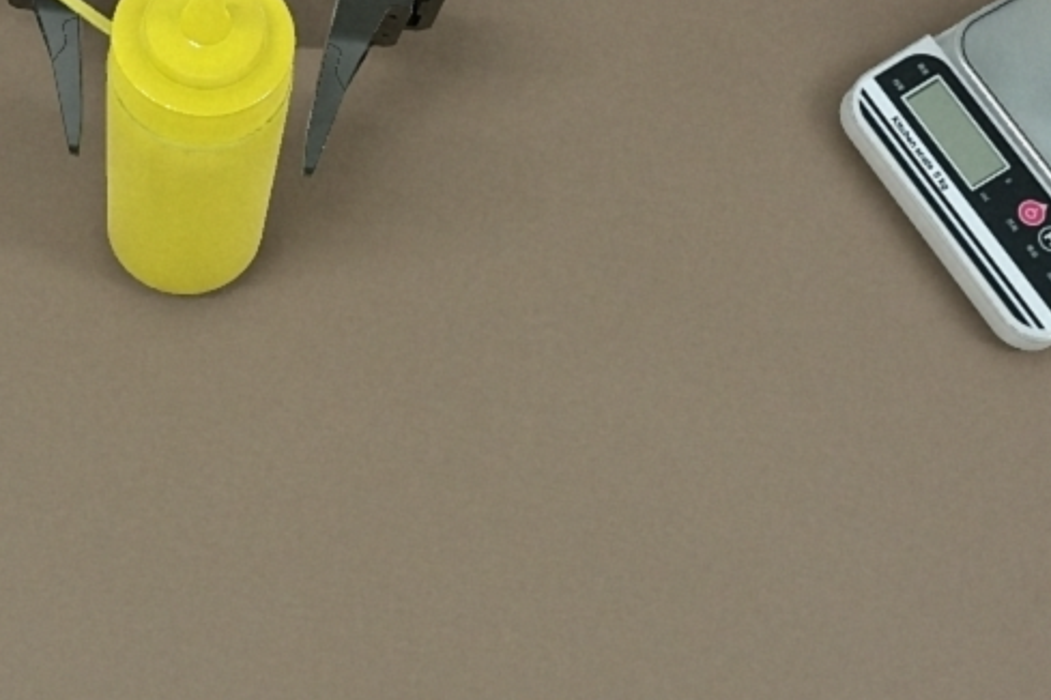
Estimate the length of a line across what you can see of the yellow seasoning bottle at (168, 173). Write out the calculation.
Actual span ≈ 6.2 cm
Edge pixels: (107, 164), (270, 188)
Apparent span = sqrt((270 - 107)^2 + (188 - 164)^2) = 165 px
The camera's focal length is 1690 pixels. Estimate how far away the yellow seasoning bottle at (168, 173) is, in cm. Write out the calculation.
Depth = focal length * actual span / apparent span = 1690 * 6.2 / 165 = 63.5 cm
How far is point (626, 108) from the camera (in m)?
0.787
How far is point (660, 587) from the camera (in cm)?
69.1
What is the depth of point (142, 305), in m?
0.707
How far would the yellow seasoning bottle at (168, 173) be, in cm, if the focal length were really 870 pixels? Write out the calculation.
Depth = focal length * actual span / apparent span = 870 * 6.2 / 165 = 32.7 cm
